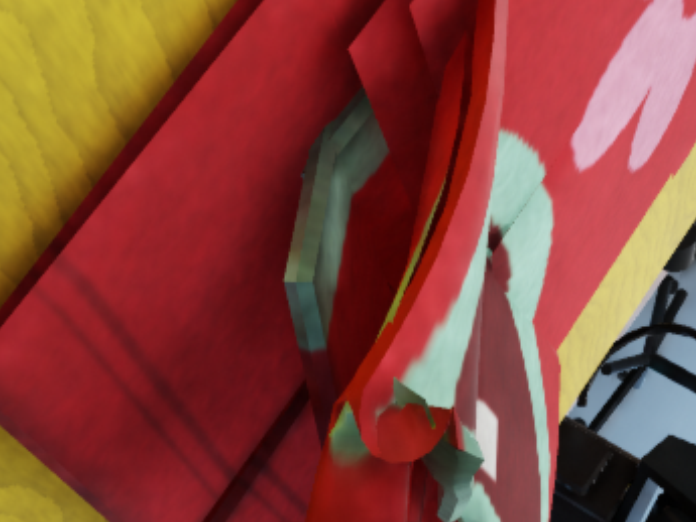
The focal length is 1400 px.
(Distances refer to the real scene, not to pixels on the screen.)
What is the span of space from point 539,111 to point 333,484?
0.312 ft

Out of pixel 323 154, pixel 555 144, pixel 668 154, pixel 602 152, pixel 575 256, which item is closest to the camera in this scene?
pixel 323 154

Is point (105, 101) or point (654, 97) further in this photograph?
point (654, 97)

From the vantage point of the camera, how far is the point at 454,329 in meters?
0.177

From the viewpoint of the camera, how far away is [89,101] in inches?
6.76

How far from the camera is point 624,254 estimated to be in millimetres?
441

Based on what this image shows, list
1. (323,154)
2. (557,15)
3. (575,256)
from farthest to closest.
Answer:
(575,256) → (557,15) → (323,154)

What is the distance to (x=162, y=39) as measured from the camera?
17.8 cm

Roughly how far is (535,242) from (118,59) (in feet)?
0.384

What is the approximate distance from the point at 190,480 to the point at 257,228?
4.7 centimetres

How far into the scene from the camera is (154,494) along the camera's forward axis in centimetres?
21.7

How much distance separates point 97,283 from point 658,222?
314mm

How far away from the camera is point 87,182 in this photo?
0.589 ft

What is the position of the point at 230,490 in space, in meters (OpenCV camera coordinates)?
(-0.021, 0.041, 0.248)

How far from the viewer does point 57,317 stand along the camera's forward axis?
6.74 inches

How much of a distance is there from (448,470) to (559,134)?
0.100m

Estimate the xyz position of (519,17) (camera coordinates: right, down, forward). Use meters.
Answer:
(0.026, -0.037, 0.215)

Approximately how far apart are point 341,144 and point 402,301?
42 millimetres

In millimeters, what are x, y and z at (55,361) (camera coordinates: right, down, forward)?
(-37, 13, 175)

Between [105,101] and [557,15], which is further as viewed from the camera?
[557,15]

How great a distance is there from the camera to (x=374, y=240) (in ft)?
0.777

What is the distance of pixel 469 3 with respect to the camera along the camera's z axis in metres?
0.198
